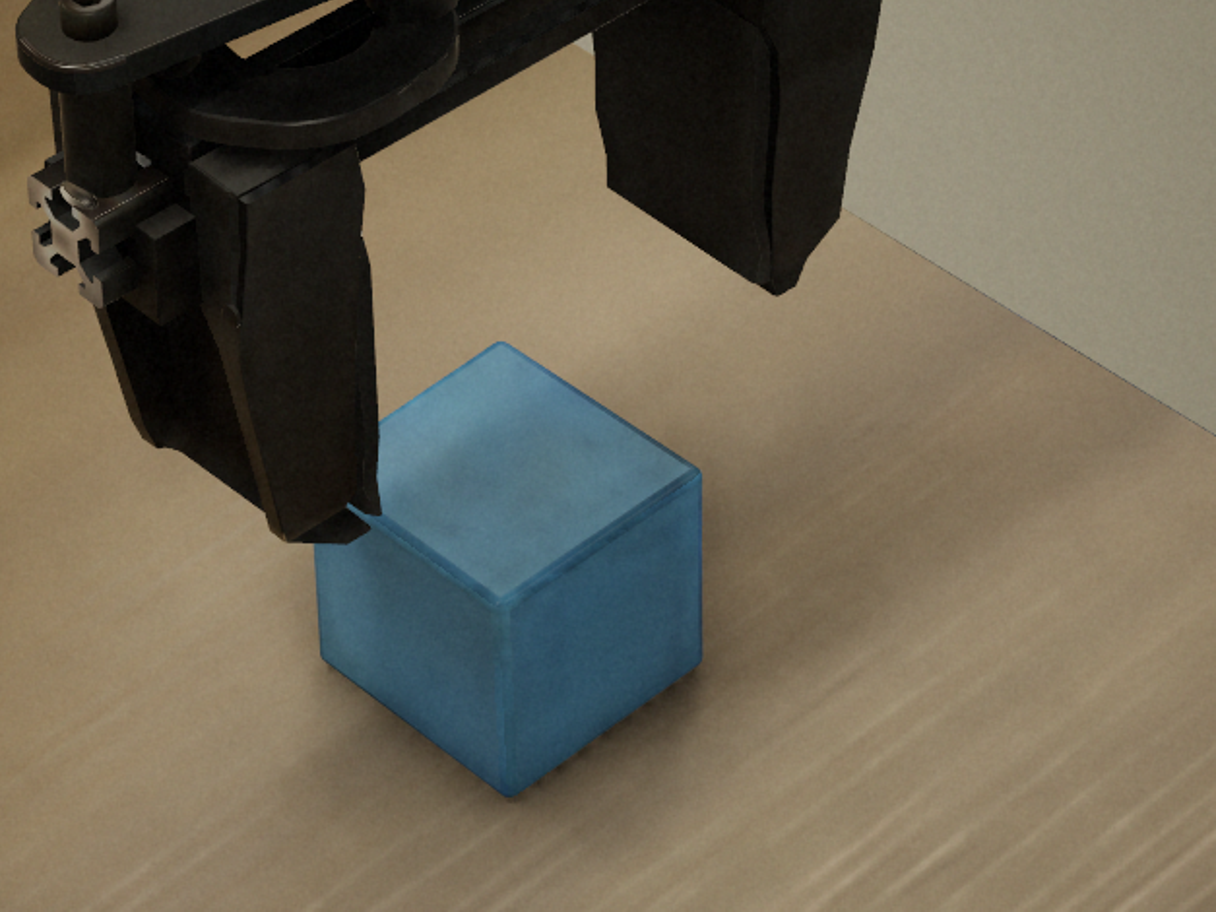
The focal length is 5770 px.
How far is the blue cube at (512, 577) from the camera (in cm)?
61.9
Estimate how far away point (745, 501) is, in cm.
64.1
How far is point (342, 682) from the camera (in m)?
0.62
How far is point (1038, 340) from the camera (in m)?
0.66
